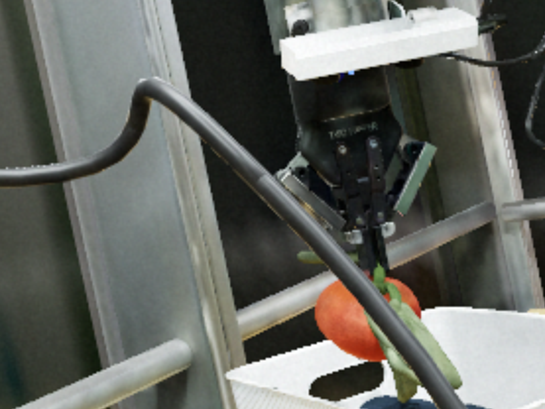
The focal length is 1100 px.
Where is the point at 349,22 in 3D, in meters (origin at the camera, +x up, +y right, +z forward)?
(0.135, 0.056, 0.822)

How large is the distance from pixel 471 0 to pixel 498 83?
0.165m

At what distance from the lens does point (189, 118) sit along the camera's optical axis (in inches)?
7.88

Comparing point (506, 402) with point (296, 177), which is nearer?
point (296, 177)

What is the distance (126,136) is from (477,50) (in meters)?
1.866

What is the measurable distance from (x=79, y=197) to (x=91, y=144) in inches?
2.76

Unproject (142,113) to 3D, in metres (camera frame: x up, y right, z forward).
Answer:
(0.018, -0.025, 0.213)

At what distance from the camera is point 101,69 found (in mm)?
1254

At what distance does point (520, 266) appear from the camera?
6.724 feet

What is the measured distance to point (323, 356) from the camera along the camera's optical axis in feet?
3.930

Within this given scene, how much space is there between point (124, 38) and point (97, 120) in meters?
0.107

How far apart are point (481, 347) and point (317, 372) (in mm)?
180

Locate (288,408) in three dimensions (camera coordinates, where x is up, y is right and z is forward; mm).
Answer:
(-188, 14, 1026)

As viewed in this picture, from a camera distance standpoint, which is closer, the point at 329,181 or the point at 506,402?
the point at 329,181

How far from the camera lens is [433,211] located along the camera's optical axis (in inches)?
83.64

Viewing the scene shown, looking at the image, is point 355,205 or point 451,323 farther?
point 451,323

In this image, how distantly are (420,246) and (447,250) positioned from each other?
0.361m

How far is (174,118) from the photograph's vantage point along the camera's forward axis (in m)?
1.237

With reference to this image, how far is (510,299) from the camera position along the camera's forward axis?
207.5 centimetres

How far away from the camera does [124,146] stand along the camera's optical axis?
21.7 centimetres

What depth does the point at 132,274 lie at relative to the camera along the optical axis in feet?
4.205
